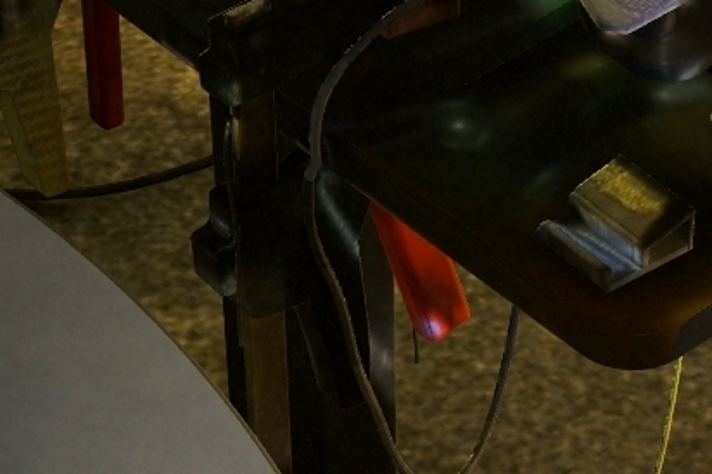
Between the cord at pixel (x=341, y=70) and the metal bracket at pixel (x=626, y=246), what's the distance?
~5.6 inches
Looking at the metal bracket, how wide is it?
~1.8 inches
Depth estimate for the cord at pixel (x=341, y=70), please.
~42.9 inches
